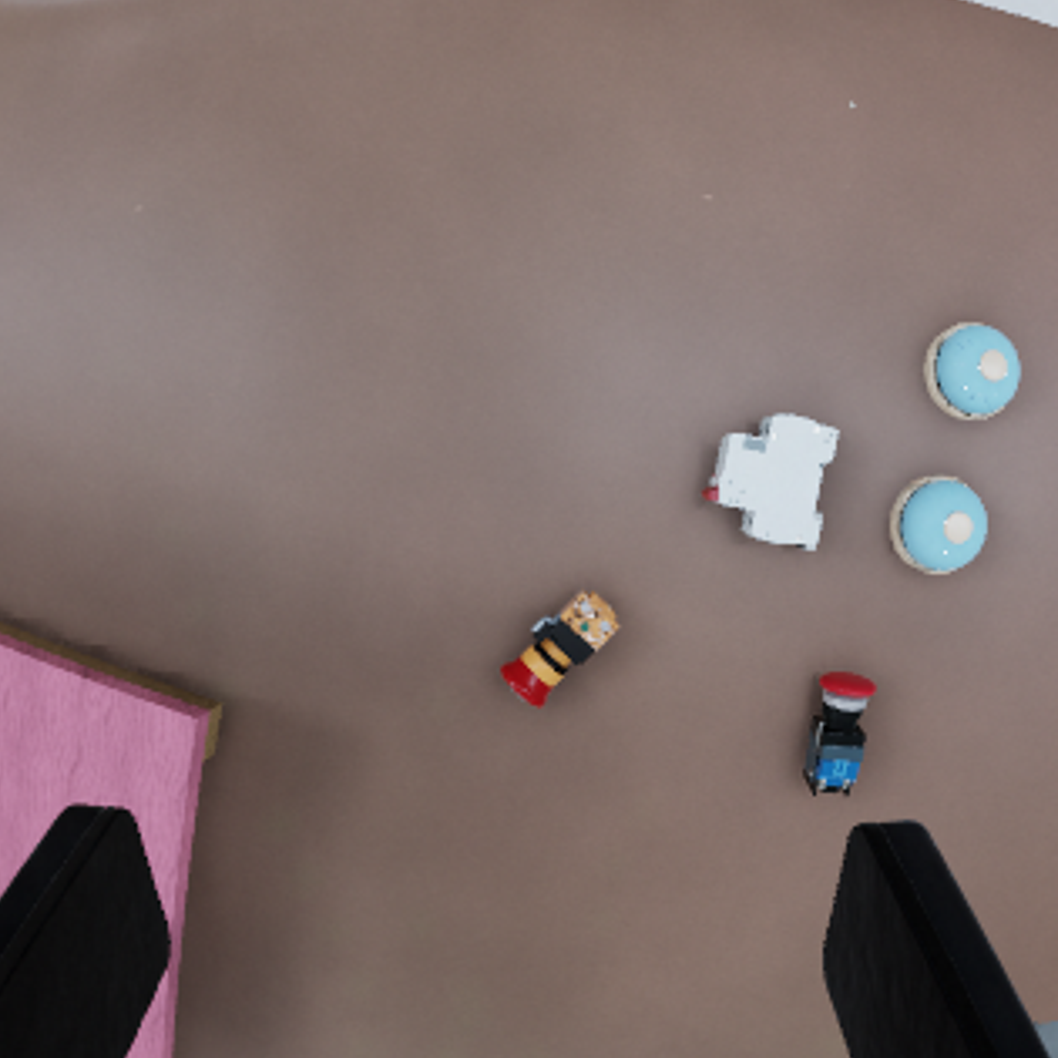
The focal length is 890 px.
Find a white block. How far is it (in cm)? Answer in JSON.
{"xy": [777, 475], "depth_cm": 53.4}
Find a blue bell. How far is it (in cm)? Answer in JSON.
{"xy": [932, 512], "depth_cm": 52.6}
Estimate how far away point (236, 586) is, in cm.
58.6
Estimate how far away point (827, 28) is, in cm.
56.9
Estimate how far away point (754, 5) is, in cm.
57.2
